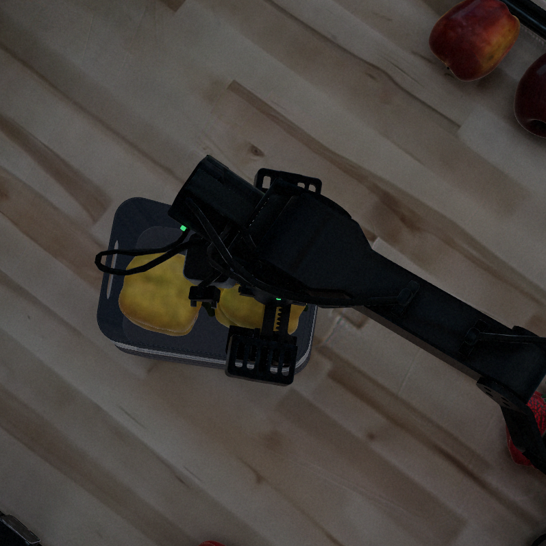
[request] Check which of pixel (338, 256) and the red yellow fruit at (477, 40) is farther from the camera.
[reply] The red yellow fruit at (477, 40).
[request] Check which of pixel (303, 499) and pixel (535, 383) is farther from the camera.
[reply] Pixel (303, 499).
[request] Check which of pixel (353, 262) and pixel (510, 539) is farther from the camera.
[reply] Pixel (510, 539).
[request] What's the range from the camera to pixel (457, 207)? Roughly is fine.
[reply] Approx. 5 feet.
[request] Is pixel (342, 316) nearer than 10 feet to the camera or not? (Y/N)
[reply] Y.
